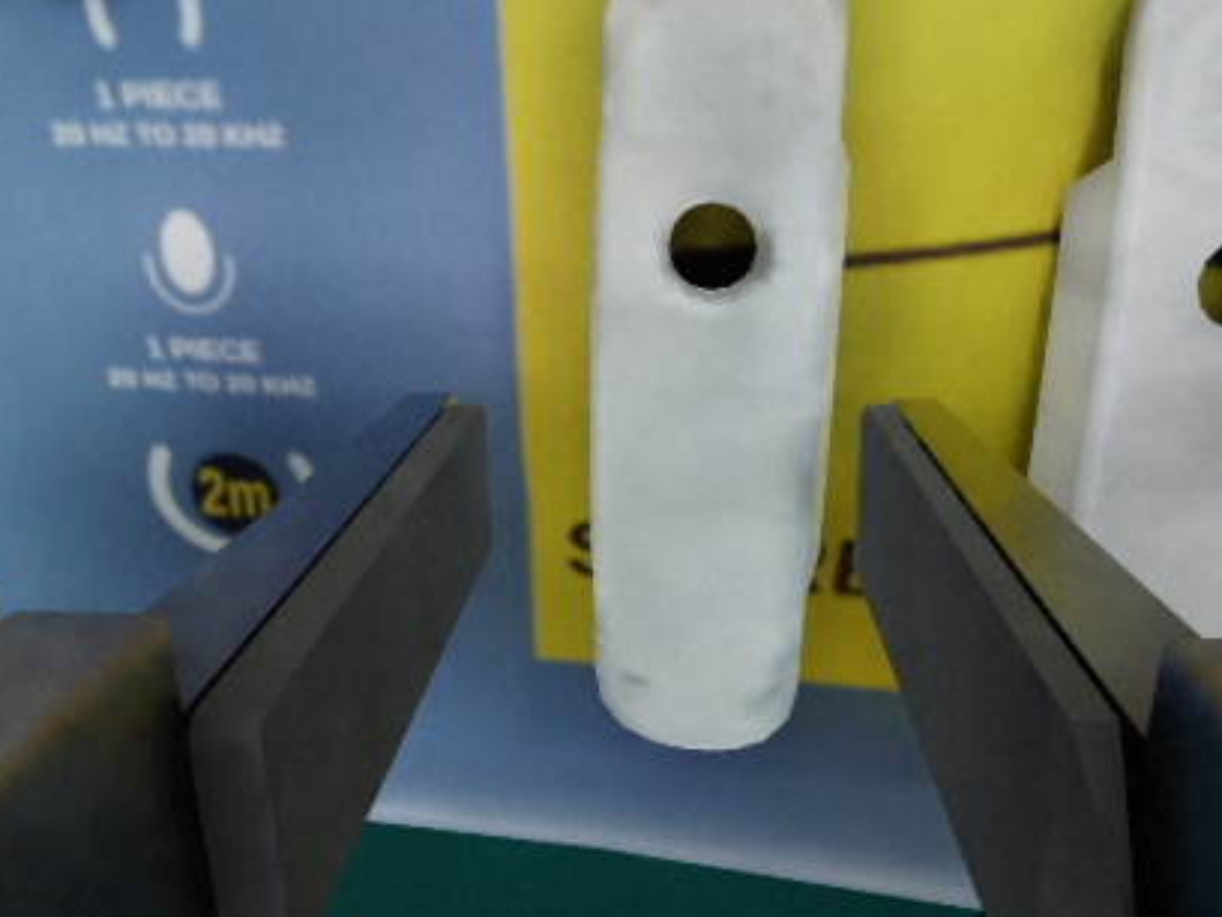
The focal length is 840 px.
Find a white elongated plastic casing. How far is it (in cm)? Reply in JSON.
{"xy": [690, 525], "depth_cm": 9.1}
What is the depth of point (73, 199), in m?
0.106
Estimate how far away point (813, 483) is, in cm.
8.9
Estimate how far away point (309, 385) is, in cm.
11.0
